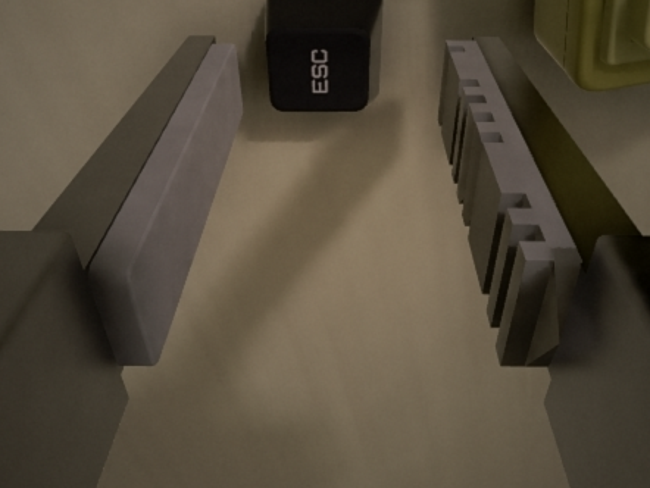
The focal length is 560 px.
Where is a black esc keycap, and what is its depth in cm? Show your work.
Pixel: (303, 47)
Opposite edges: (266, 51), (380, 51)
Span in the image = 380 - 266 = 114 px
Actual span ≈ 1.8 cm
Depth = focal length * actual span / span in the image = 560 * 1.8 / 114 = 8.8 cm
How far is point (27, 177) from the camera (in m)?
0.11
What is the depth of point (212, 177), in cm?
6.4
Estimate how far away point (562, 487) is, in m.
0.17
